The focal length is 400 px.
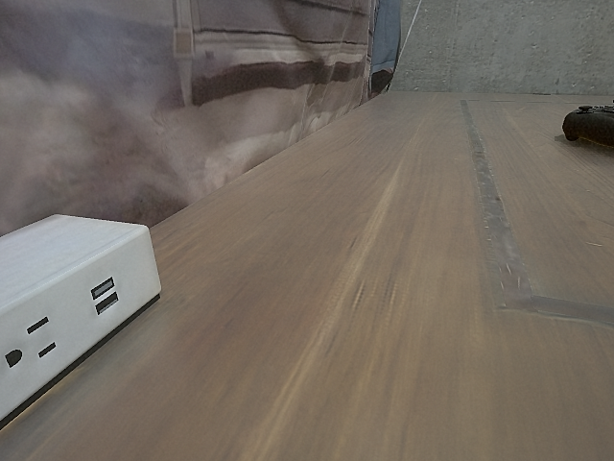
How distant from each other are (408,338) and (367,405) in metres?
0.05

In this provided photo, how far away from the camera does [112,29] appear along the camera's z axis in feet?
0.98

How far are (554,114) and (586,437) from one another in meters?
0.90

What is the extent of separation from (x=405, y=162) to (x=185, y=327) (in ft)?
1.26

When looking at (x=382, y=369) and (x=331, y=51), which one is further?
(x=331, y=51)

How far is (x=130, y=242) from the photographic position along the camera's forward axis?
207 mm

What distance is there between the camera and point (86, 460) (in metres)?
0.14

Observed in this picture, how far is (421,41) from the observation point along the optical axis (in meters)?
1.32

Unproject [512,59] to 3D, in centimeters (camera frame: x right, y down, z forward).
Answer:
(64.6, -53.8, 124.6)

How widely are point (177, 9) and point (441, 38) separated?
1170 millimetres

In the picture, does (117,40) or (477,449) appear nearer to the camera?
(477,449)

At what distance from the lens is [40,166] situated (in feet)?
0.75

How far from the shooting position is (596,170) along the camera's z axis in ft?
1.55

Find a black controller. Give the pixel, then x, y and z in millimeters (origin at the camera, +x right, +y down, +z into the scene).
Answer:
(599, 128), at (417, -146, 567)

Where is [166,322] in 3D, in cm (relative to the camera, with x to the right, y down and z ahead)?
(-7.6, 5.0, 21.5)

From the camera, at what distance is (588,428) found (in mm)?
153

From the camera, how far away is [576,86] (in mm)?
1213

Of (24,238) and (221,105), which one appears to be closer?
(24,238)
